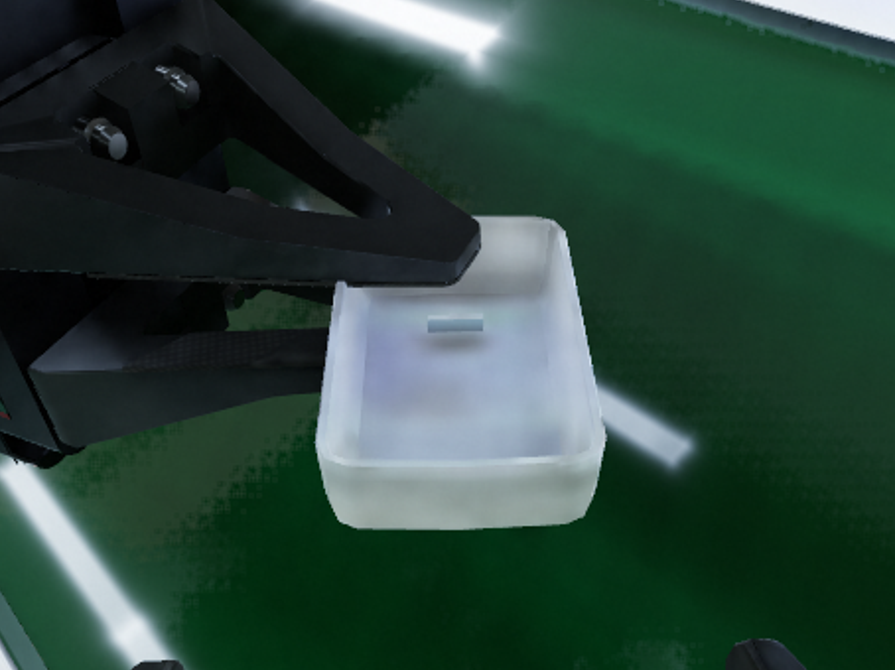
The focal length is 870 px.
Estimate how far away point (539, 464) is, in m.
0.114
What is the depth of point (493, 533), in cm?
25.6
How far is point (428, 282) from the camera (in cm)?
14.2
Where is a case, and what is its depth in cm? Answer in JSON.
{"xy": [448, 363], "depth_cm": 15.1}
